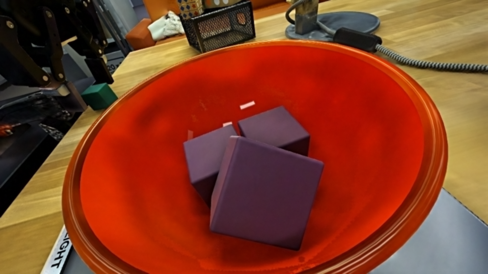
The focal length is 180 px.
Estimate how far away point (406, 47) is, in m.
0.224
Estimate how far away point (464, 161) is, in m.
0.112
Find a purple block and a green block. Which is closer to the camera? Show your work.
Purple block: at (270, 189), depth ≈ 4.7 cm
Green block: at (95, 98), depth ≈ 23.8 cm
Depths: 4.7 < 23.8
Closer to the camera: purple block
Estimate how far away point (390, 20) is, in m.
0.297
